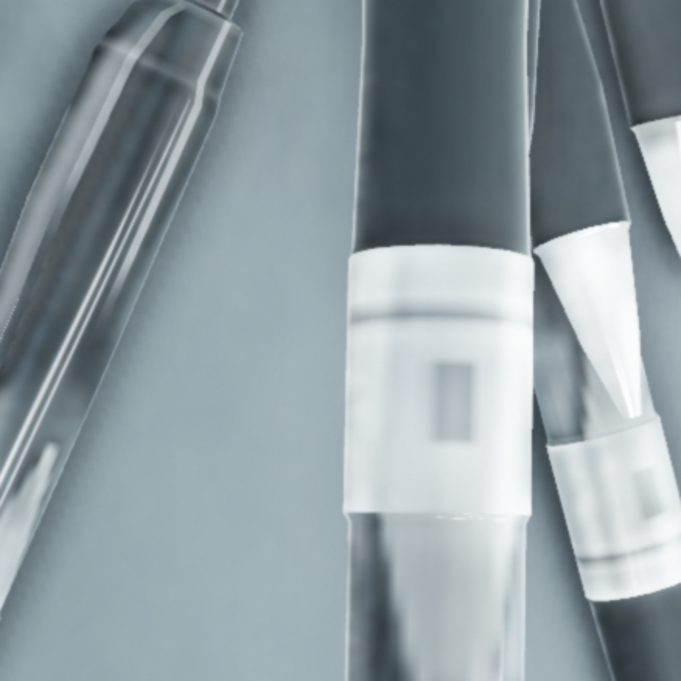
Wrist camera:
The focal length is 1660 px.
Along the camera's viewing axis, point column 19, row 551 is sixteen centimetres out.
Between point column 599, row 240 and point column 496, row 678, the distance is five centimetres.
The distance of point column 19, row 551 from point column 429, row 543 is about seven centimetres.
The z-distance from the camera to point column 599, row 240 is fourteen centimetres.
